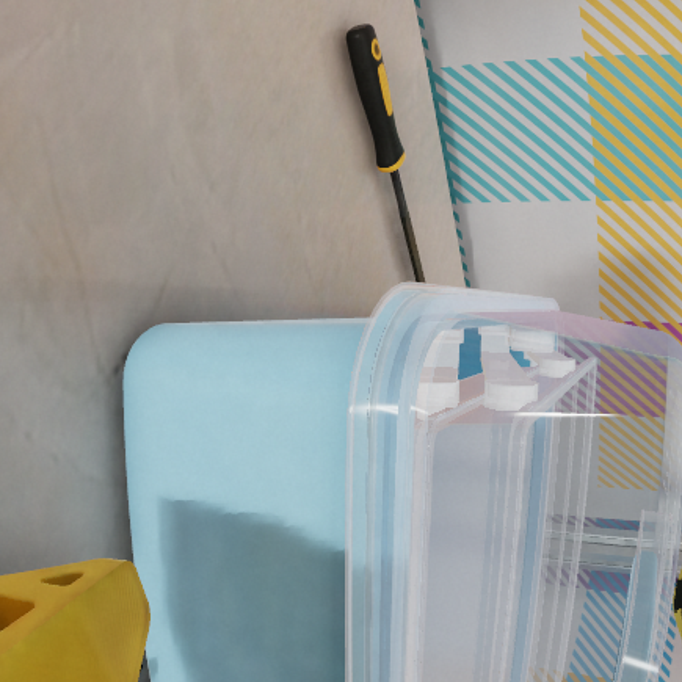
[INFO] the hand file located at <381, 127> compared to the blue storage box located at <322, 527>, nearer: the blue storage box
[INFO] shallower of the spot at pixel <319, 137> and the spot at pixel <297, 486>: the spot at pixel <297, 486>
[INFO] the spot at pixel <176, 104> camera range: 14.2 cm
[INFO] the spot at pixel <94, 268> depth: 12.6 cm
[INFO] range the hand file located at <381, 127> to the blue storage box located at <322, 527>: 17.0 cm
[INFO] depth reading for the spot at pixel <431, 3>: 29.8 cm
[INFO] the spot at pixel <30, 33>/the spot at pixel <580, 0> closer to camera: the spot at pixel <30, 33>
